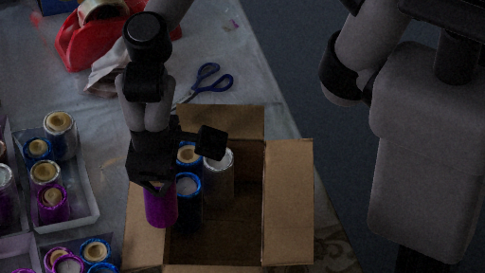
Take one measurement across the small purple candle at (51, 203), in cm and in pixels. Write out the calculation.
Actual size: about 5.0 cm
Edge pixels: (37, 206), (68, 201)
Size in the image = sqrt((68 - 37)^2 + (206 - 201)^2) = 31 px
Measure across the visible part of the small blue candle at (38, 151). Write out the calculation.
Actual size: about 5.3 cm
Edge pixels: (23, 157), (52, 146)
Size in the image = sqrt((52 - 23)^2 + (157 - 146)^2) = 31 px
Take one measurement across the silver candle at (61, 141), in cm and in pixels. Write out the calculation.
Actual size: about 9.2 cm
Edge pixels: (56, 110), (64, 160)
Size in the image = sqrt((64 - 56)^2 + (160 - 110)^2) = 51 px
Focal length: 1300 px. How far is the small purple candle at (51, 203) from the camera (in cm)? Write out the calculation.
Distance = focal length * actual size / size in the image = 1300 * 5.0 / 31 = 209.7 cm
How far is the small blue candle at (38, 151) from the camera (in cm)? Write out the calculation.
Distance = focal length * actual size / size in the image = 1300 * 5.3 / 31 = 222.3 cm
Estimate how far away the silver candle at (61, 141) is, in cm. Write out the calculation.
Distance = focal length * actual size / size in the image = 1300 * 9.2 / 51 = 234.5 cm
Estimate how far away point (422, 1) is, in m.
1.750
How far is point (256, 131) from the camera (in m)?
2.170
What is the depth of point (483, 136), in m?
1.812
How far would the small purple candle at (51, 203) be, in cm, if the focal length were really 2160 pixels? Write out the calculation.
Distance = focal length * actual size / size in the image = 2160 * 5.0 / 31 = 348.4 cm
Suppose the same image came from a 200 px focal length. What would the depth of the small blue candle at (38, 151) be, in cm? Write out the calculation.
Distance = focal length * actual size / size in the image = 200 * 5.3 / 31 = 34.2 cm
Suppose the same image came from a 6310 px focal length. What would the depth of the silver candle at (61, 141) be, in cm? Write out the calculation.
Distance = focal length * actual size / size in the image = 6310 * 9.2 / 51 = 1138.3 cm
